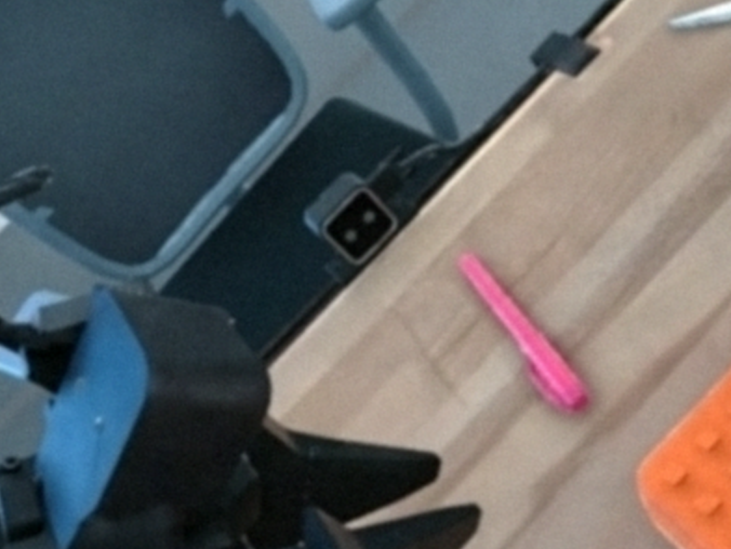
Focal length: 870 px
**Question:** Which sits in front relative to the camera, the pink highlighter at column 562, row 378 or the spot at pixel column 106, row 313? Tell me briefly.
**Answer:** The spot at pixel column 106, row 313 is closer to the camera.

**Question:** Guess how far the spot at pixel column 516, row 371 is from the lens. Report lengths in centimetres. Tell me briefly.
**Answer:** 48.5 cm, roughly.

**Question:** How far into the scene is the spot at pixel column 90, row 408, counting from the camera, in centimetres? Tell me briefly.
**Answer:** About 21.7 cm.

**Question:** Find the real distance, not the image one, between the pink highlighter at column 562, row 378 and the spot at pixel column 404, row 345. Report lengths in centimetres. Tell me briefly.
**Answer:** I'd say 12.5 cm.

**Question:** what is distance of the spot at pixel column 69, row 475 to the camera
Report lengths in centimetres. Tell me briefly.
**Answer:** That's 21.8 cm.

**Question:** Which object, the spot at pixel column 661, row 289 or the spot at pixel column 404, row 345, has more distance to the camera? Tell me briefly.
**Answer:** The spot at pixel column 404, row 345, by depth.

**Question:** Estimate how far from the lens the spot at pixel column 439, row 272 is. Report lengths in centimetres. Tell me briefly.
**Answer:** It's roughly 56.4 cm from the lens.

